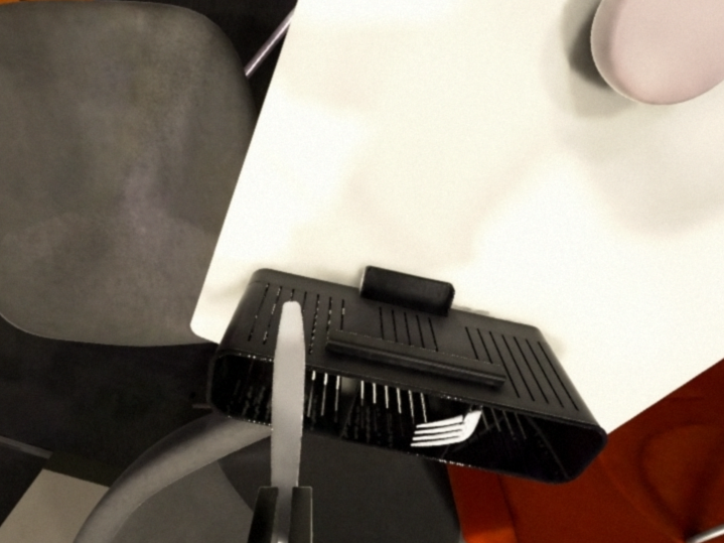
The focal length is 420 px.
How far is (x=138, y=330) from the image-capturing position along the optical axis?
0.671 metres

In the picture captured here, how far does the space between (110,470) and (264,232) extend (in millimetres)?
1622

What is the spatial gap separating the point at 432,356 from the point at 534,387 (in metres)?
0.076

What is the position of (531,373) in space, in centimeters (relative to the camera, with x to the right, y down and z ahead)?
(11.8, 7.4, 31.1)

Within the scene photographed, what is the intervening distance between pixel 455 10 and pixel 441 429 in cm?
25.6

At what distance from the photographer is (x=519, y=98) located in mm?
297

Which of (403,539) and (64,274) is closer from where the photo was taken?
(64,274)

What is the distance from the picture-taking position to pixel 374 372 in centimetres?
26.5

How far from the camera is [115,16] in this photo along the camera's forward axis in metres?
0.496

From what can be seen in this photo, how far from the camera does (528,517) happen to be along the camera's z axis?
60.1cm

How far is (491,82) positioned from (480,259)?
12.4cm

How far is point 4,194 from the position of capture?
0.553m

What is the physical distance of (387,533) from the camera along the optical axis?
909 millimetres

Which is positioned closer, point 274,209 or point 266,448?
point 274,209

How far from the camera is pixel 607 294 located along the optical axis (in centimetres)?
36.5

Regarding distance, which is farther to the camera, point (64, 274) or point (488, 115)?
point (64, 274)

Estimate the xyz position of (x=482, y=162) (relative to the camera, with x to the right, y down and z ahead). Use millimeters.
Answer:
(81, -74, 314)
